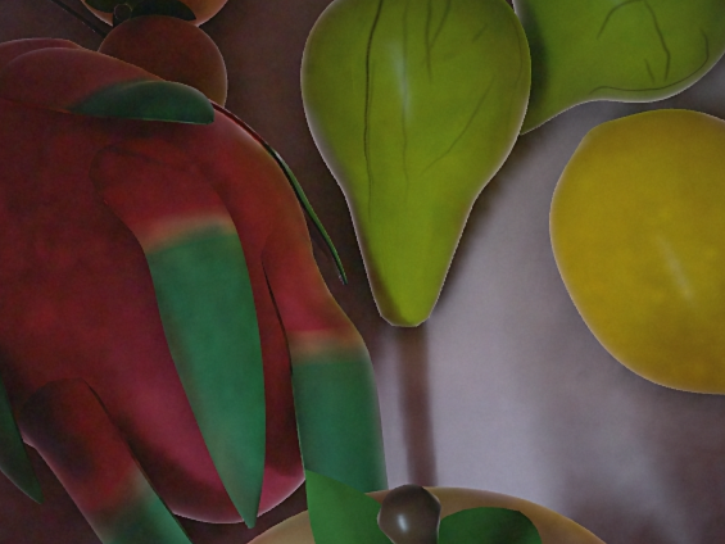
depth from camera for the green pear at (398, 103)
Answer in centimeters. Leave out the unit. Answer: 21.2
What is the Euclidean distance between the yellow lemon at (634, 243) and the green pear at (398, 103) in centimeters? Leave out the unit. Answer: 6.7
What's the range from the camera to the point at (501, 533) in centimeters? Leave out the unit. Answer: 7.7
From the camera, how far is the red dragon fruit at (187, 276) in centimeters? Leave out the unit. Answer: 17.3
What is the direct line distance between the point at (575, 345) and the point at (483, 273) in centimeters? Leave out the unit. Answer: 3.4
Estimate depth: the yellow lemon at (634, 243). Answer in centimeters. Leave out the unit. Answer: 19.7
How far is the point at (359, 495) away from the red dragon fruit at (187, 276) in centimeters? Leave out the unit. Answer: 10.3
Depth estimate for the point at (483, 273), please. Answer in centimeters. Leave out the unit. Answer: 25.3
